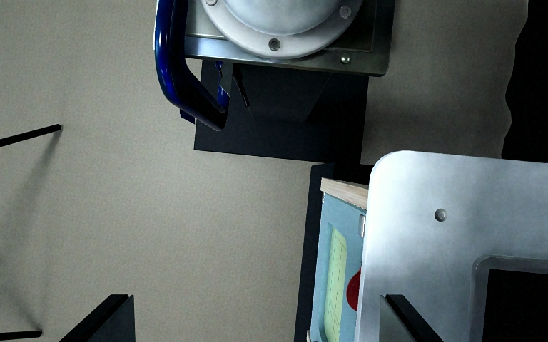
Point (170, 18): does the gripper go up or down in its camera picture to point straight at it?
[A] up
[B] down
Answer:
[A] up
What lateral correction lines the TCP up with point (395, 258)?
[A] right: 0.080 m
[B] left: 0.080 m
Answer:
[A] right: 0.080 m
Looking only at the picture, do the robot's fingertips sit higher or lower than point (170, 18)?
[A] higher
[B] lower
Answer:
[B] lower
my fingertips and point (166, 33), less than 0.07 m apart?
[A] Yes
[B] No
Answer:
[B] No
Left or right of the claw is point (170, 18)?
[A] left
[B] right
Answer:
[A] left
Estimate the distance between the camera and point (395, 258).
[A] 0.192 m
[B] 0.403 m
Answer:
[A] 0.192 m
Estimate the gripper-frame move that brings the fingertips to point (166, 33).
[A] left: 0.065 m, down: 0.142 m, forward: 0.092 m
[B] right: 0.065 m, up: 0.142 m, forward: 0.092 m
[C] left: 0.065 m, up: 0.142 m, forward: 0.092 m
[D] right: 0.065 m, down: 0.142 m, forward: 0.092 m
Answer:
[C] left: 0.065 m, up: 0.142 m, forward: 0.092 m
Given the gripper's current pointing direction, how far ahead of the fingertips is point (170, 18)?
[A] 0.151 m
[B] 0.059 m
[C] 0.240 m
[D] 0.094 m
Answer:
[D] 0.094 m
